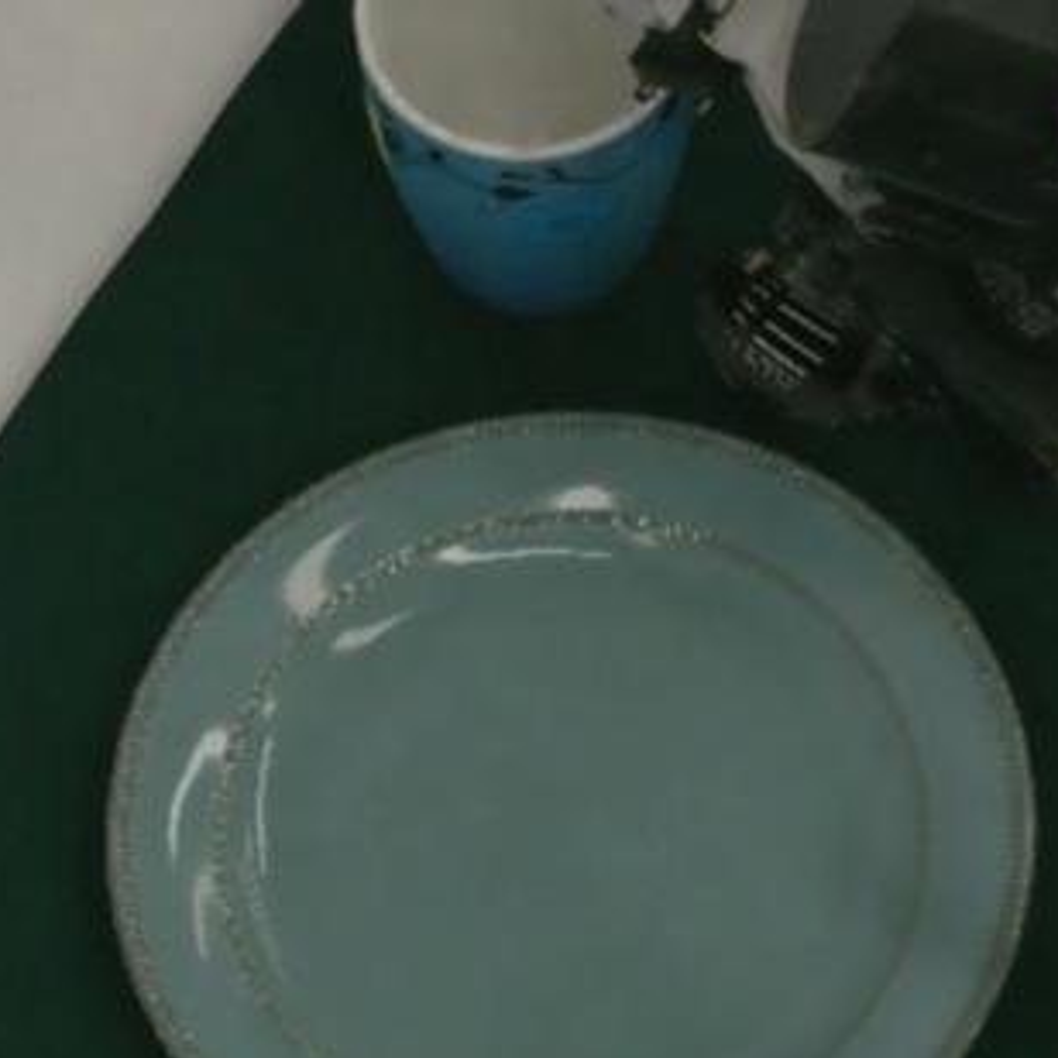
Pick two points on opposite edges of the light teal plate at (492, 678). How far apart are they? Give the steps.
Real span ≈ 22.2 cm
Opposite edges: (107, 836), (1033, 836)
Span in the image = 1033 - 107 = 926 px
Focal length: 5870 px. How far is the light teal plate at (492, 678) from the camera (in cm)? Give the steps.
Depth = focal length × real span / span in the image = 5870 × 22.2 / 926 = 140.7 cm
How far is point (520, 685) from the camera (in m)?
1.44
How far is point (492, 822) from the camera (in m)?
1.42
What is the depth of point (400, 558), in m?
1.44
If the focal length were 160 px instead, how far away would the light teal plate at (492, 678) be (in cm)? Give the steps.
Depth = focal length × real span / span in the image = 160 × 22.2 / 926 = 3.8 cm
